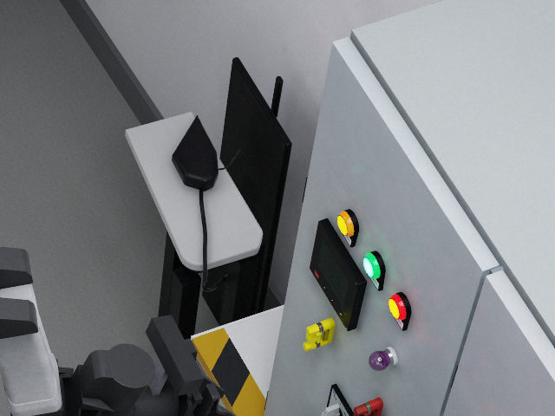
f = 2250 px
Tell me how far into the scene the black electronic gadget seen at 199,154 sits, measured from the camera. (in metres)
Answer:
Approx. 3.4 meters
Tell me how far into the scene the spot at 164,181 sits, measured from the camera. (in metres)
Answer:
Approx. 3.4 meters
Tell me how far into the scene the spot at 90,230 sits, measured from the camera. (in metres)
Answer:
Approx. 4.1 meters
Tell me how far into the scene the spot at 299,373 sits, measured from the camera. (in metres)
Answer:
Approx. 2.8 meters
